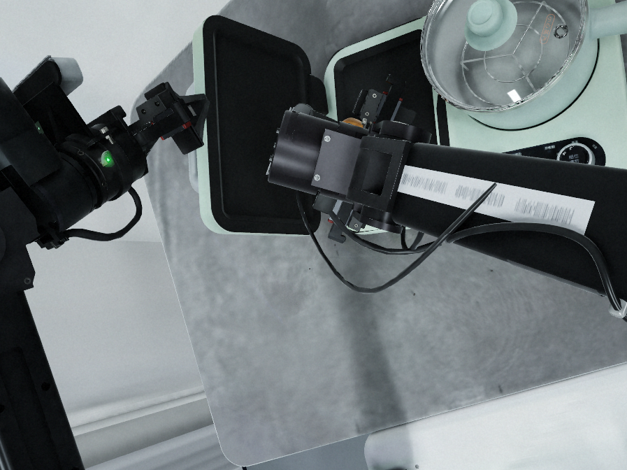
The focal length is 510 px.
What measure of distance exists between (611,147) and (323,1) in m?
0.493

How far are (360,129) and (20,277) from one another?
26.4 centimetres

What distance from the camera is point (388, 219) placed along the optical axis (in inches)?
13.45

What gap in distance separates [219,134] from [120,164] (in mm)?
188

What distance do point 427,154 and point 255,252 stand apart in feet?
1.953

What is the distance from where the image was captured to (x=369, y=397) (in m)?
0.718

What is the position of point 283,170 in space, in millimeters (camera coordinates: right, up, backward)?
(-23, 50, -390)

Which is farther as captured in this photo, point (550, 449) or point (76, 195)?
point (550, 449)

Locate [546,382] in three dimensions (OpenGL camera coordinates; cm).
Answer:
(27.0, -17.1, -58.0)

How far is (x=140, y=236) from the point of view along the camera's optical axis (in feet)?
5.876

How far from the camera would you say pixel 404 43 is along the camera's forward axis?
0.654 meters

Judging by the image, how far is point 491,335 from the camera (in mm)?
619

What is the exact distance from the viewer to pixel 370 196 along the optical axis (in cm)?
32.3

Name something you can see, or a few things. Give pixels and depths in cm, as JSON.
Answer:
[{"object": "green small pot", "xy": [553, 100], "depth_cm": 49.2}, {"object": "clear lid", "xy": [495, 17], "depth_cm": 44.7}]

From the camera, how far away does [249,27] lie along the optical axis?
62.8cm

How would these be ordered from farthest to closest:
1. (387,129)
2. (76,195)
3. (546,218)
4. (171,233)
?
1. (171,233)
2. (76,195)
3. (387,129)
4. (546,218)

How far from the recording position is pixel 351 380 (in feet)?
2.417

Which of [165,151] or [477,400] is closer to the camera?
[477,400]
